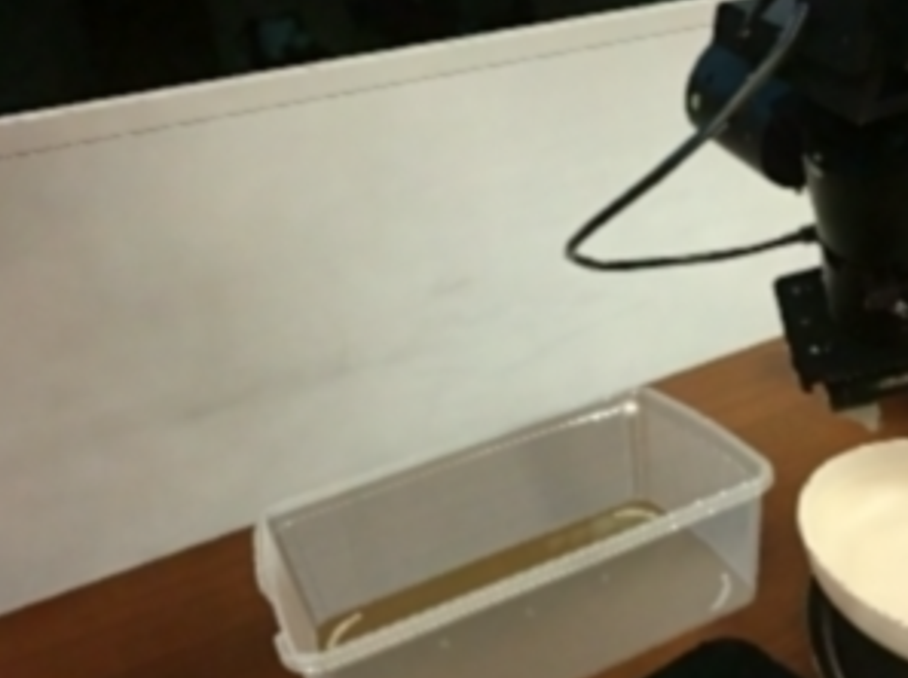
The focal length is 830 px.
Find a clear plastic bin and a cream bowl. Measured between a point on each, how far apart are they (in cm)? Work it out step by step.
Clear plastic bin: pixel (634, 514), depth ~ 67.5 cm
Cream bowl: pixel (885, 575), depth ~ 53.7 cm
Gap across the image ~ 14.5 cm
Depth gap = 67.5 - 53.7 = 13.8 cm
Distance = sqrt(gap across the image**2 + depth gap**2) = sqrt(14.5**2 + 13.8**2) = 20.0 cm
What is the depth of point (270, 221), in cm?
71.1
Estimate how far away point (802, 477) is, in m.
0.694
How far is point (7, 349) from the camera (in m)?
0.652
